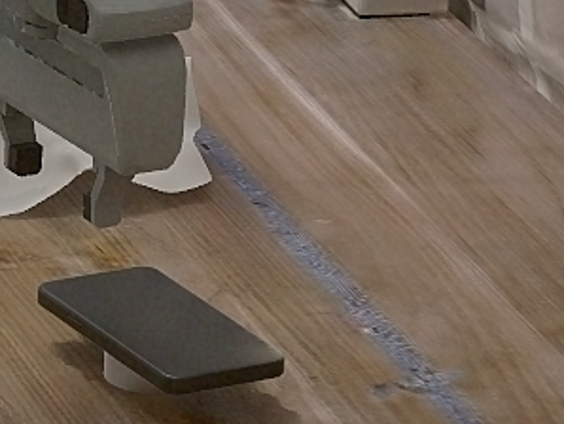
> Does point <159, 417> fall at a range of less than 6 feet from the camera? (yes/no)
No
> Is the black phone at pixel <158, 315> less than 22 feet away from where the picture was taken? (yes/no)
Yes
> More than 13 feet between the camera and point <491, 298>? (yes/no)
No
